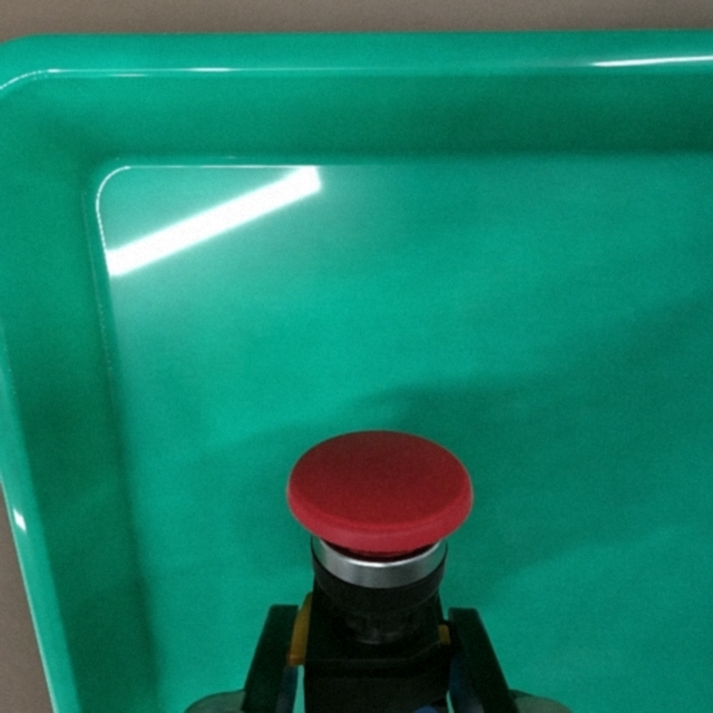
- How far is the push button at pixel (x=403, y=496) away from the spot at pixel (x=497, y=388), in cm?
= 6
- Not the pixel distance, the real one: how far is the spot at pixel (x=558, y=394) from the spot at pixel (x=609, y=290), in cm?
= 3
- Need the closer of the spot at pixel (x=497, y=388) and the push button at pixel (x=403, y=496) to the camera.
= push button at pixel (x=403, y=496)
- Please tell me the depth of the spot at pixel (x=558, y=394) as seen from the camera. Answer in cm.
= 15
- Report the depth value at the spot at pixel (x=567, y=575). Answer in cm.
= 16
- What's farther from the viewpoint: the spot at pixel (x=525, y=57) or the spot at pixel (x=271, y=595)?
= spot at pixel (x=271, y=595)
